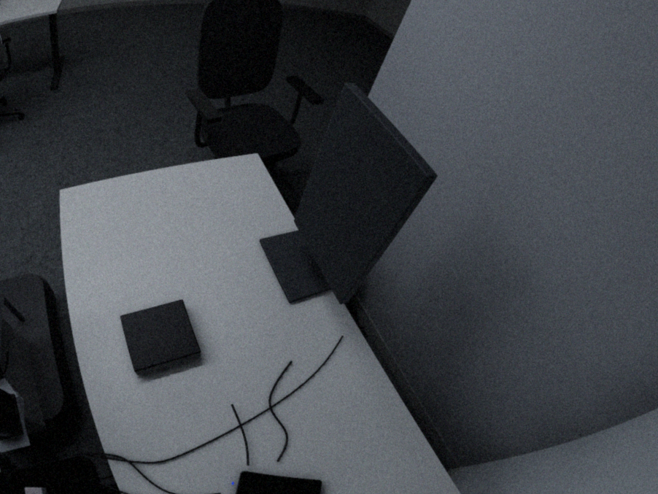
Depth reading at the spot at column 332, row 295 (centimeters)?
96.9 cm.

From the camera, how far is the spot at column 569, row 158 (centimeters)?
78.3 cm.

If I'm looking through this camera, how far away is the black case near column 168, row 322 (centimeters)?
74.3 cm.

quick q: the spot at column 298, row 237 farther from cam than the monitor near column 343, row 207?
Yes.

is the spot at column 415, row 394 behind the spot at column 447, row 345 depth-wise
Yes.

Find the distance between the spot at column 379, row 267 and the camera. (in centimeters)
162.4 cm.

depth from camera for the spot at column 336, row 443
(in centimeters)
73.0 cm.

